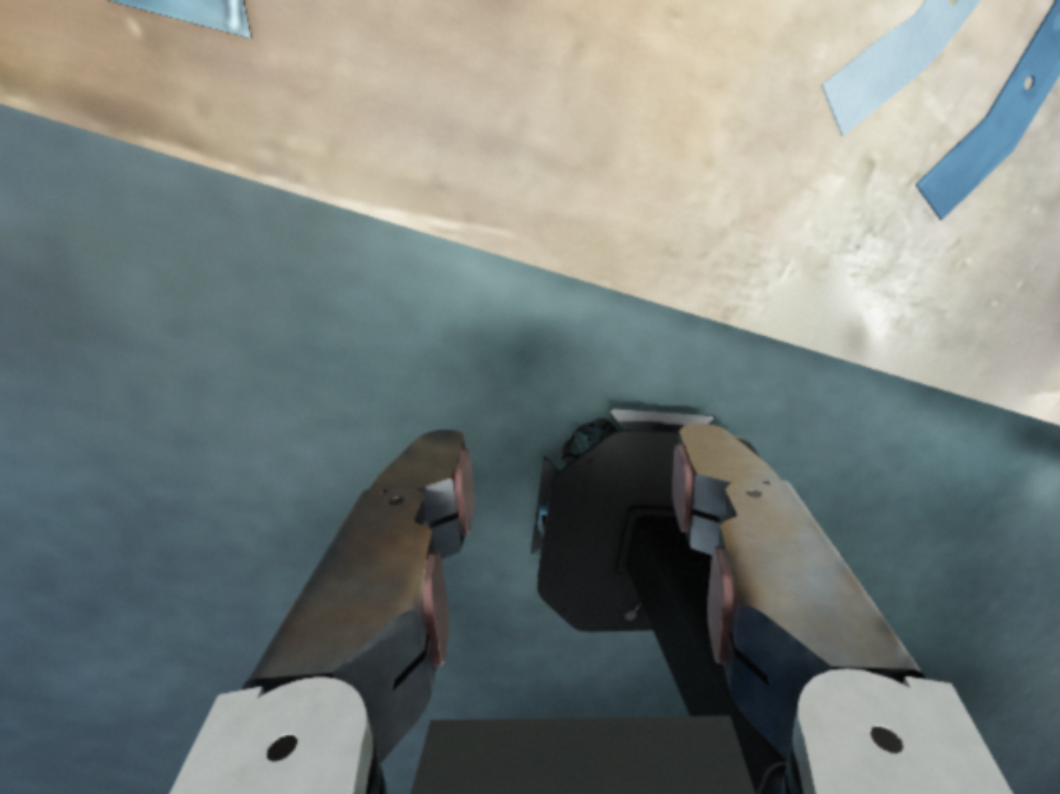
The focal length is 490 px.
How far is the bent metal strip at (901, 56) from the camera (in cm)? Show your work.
True size ≈ 3.4 cm
Edges: (884, 35), (917, 76)
Size in the image = √((917 − 884)² + (76 − 35)²) = 53 px
Depth = focal length × true size / size in the image = 490 × 3.4 / 53 = 31.4 cm
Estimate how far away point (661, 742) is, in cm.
6.2
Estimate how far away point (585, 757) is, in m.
0.060
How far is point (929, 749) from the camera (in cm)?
8.4
